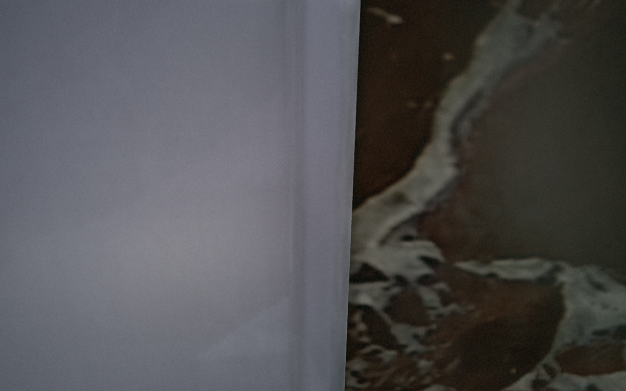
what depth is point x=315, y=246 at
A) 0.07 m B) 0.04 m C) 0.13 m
A

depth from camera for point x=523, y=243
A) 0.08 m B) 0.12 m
A

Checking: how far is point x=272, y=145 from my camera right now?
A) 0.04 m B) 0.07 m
B

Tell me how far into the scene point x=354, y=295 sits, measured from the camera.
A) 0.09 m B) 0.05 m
A

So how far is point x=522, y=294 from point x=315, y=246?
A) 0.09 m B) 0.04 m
B

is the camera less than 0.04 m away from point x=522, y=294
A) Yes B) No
B

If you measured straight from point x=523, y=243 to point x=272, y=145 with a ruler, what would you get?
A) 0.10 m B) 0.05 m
B

